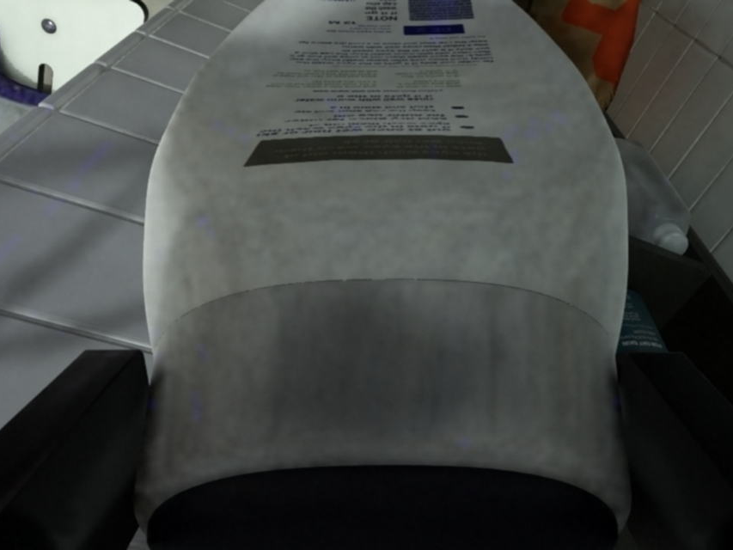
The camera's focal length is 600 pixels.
> Depth to the white bottle at column 387, row 180, please.
1: 2cm
2: 9cm
3: 4cm
2
> Depth to the spot at column 237, row 144, please.
1: 19cm
2: 12cm
2
> Depth to the spot at column 296, row 82, please.
1: 16cm
2: 9cm
1
